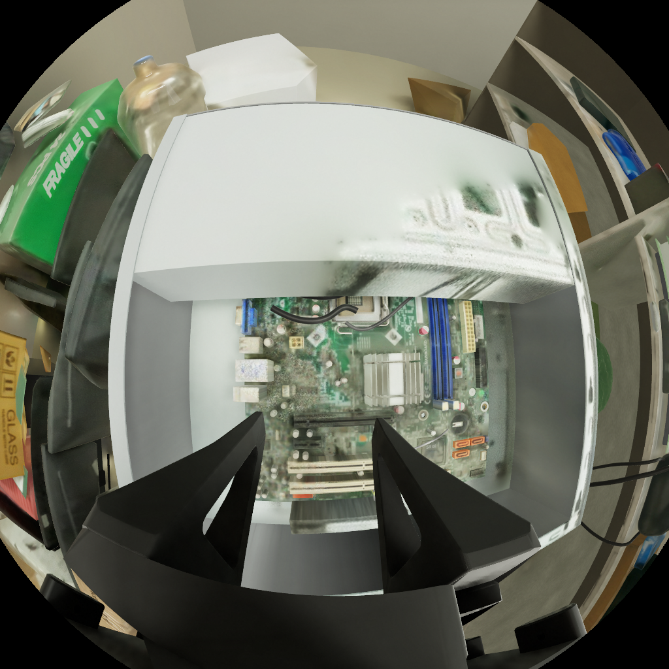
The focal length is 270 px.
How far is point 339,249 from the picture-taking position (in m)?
0.138

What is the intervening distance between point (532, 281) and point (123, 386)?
274 millimetres

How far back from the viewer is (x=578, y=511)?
0.126m

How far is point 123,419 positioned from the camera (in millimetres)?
113

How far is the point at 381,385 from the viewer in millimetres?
212

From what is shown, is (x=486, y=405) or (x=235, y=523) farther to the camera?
(x=486, y=405)

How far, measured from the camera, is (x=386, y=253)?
5.53 inches

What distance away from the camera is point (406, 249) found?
0.142 m

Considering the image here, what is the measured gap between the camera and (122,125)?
0.381m

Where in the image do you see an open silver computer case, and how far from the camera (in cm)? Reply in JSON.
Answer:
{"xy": [279, 222], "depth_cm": 13.8}

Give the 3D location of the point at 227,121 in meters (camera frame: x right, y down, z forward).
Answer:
(-0.081, -0.161, 0.148)

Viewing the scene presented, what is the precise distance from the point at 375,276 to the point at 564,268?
157 millimetres

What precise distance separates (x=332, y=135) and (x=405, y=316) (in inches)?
6.74

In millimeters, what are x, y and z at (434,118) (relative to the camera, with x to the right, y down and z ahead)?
(84, -182, 165)

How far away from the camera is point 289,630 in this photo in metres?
0.021

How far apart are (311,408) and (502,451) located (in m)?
0.220

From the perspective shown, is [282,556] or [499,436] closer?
[282,556]

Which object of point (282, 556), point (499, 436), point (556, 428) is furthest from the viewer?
point (499, 436)
